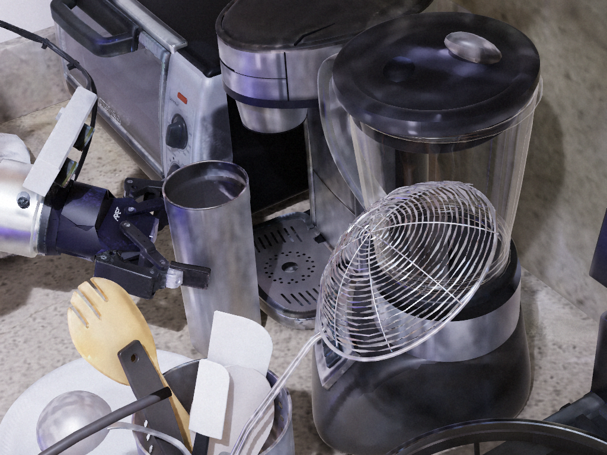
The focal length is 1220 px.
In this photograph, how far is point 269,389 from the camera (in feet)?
3.10

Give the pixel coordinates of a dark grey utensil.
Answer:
(140, 386)

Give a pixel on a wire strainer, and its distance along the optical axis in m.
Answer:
(374, 207), 0.891 m

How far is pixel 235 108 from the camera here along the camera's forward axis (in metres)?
1.28

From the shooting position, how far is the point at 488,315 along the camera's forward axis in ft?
3.37

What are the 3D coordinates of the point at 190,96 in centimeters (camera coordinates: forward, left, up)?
(126.9, 11.7, 13.6)

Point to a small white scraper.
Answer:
(213, 423)

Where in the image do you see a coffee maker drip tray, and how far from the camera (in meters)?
(270,286), 1.272 meters

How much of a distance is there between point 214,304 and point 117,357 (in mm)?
276

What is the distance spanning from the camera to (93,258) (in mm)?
1171

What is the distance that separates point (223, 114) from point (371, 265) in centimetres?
30.0

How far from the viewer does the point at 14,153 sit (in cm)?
146.2

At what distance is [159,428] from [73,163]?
0.960 ft

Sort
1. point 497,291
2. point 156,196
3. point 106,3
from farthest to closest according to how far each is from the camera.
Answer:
point 106,3 > point 156,196 > point 497,291

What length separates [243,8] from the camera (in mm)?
1133

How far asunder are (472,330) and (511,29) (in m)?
0.25

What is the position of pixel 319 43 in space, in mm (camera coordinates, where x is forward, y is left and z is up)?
(1071, -14, 161)

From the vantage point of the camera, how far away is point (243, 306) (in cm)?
118.3

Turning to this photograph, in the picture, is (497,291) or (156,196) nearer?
(497,291)

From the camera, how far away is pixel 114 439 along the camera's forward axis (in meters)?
1.13

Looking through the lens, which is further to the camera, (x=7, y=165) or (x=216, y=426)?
(x=7, y=165)
